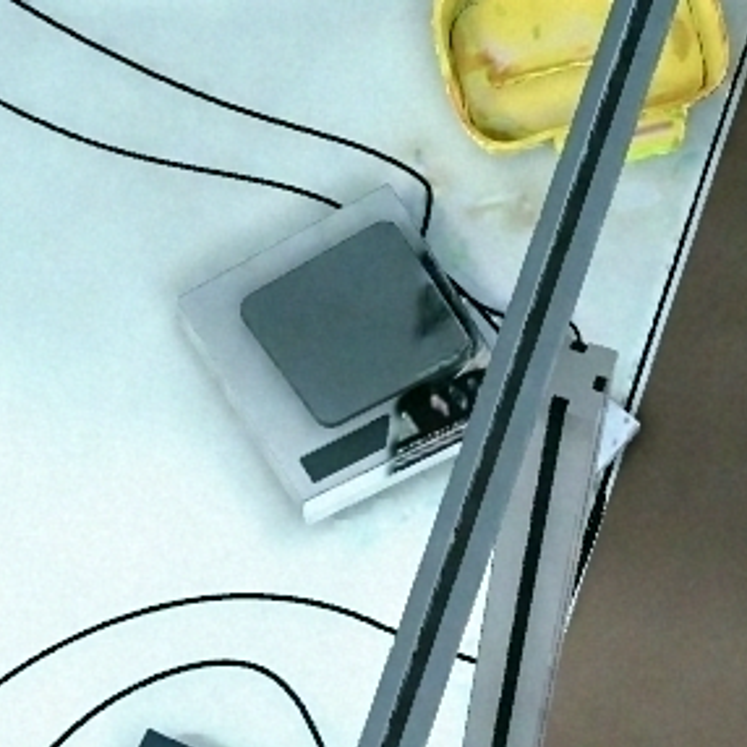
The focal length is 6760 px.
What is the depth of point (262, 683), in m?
4.566
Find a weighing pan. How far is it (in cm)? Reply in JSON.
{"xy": [369, 293], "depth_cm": 462.5}
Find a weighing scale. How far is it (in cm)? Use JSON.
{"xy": [267, 408], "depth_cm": 460.4}
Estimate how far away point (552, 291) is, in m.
3.364
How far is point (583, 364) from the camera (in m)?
3.373
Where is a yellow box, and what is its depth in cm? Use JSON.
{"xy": [659, 129], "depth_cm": 468.7}
